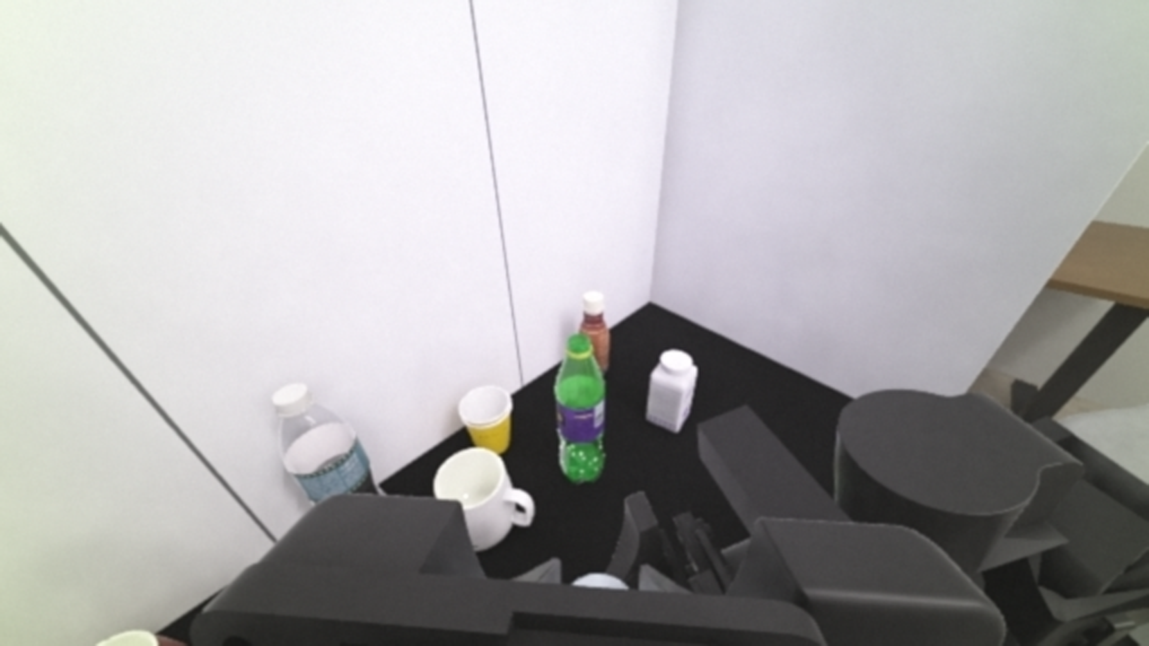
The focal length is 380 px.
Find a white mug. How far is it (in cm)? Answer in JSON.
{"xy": [492, 485], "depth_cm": 53.5}
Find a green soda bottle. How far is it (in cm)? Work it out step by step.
Location: (578, 417)
Edge pixels: (556, 409), (605, 409)
Apparent span = 605 - 556 = 49 px
True span ≈ 6.0 cm
Depth = focal length * true span / apparent span = 380 * 6.0 / 49 = 46.5 cm
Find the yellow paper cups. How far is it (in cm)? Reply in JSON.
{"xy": [489, 401], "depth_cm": 60.3}
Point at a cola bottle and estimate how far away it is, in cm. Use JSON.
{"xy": [315, 440], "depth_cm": 38.2}
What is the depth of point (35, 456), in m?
0.303
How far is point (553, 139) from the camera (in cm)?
56.4
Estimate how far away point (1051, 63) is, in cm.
39.4
